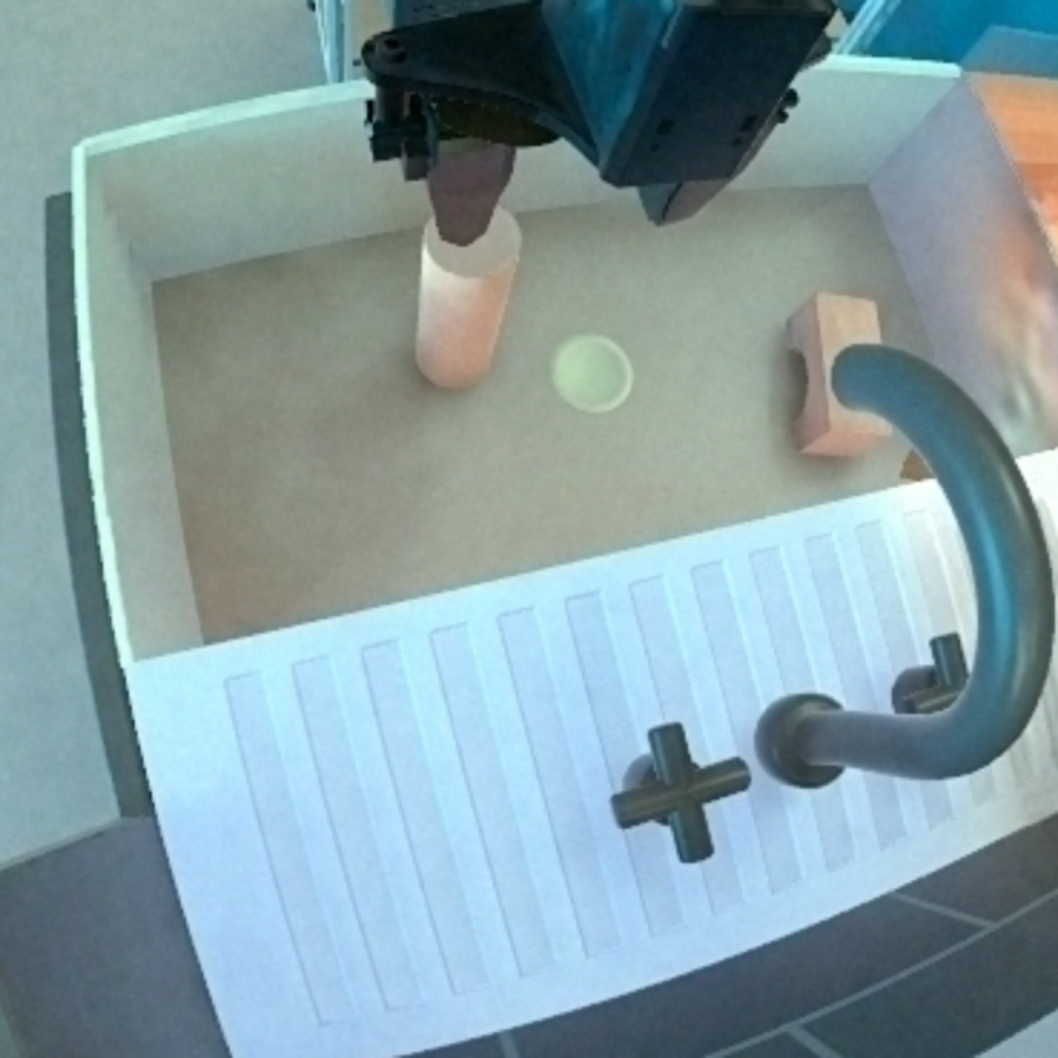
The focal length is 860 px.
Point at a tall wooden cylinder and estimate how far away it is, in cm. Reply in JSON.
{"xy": [474, 285], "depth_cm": 24.3}
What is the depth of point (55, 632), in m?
0.688
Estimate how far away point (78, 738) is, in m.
0.675
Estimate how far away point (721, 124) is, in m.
0.131
